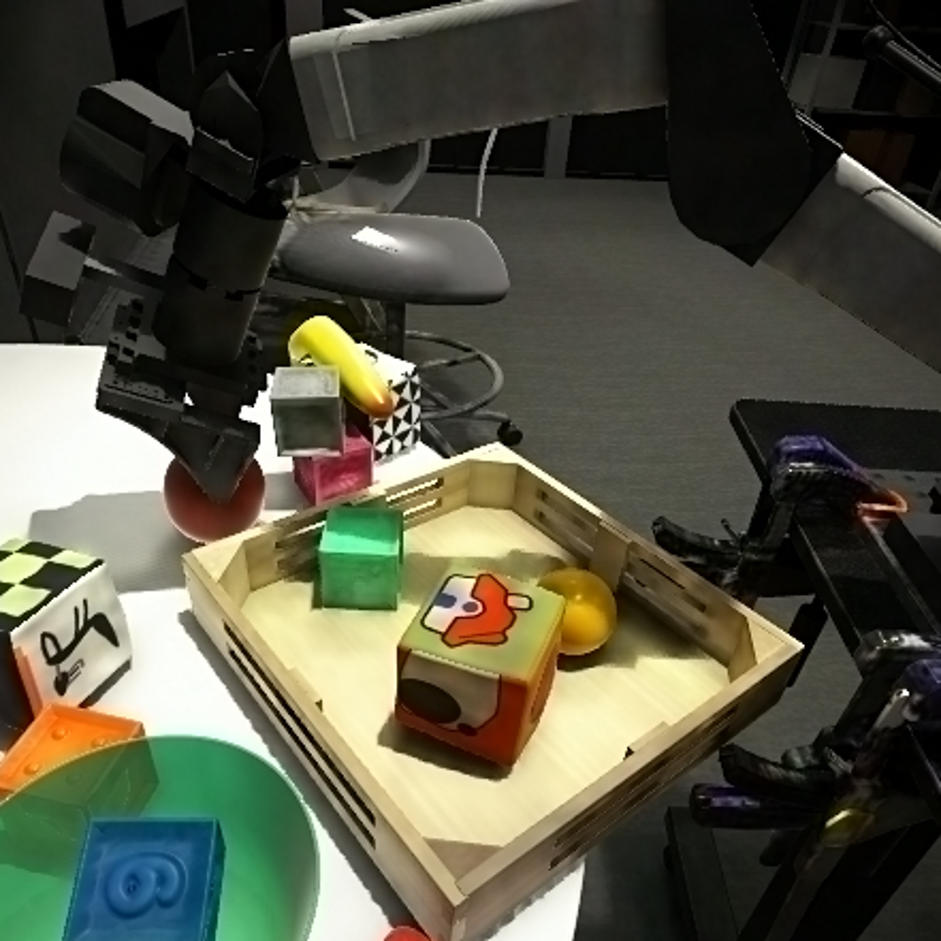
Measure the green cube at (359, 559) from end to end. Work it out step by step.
True size ≈ 7.4 cm
Opposite edges: (358, 609), (362, 508)
Apparent size = √((362 - 358)² + (609 - 508)²) = 101 px
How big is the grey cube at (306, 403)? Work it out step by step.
True size ≈ 7.4 cm
Opposite edges: (305, 367), (309, 456)
Apparent size = √((309 - 305)² + (456 - 367)²) = 89 px
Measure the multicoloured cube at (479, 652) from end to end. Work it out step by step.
True size ≈ 10.3 cm
Opposite edges: (445, 740), (510, 578)
Apparent size = √((510 - 445)² + (740 - 578)²) = 175 px
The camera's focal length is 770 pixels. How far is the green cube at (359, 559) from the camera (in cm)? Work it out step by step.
Distance from the camera = focal length × true size / apparent size = 770 × 7.4 / 101 = 56.4 cm
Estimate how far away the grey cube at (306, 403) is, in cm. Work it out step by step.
Distance from the camera = focal length × true size / apparent size = 770 × 7.4 / 89 = 64.0 cm
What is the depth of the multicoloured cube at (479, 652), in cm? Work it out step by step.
Distance from the camera = focal length × true size / apparent size = 770 × 10.3 / 175 = 45.3 cm
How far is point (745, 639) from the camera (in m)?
0.498
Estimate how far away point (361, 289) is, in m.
1.590
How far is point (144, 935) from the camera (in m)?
0.314
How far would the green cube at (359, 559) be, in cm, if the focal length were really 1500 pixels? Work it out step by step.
Distance from the camera = focal length × true size / apparent size = 1500 × 7.4 / 101 = 109.9 cm
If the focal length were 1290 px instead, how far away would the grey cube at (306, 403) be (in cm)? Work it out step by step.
Distance from the camera = focal length × true size / apparent size = 1290 × 7.4 / 89 = 107.3 cm
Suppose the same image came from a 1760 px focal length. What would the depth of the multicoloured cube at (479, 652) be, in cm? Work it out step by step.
Distance from the camera = focal length × true size / apparent size = 1760 × 10.3 / 175 = 103.6 cm
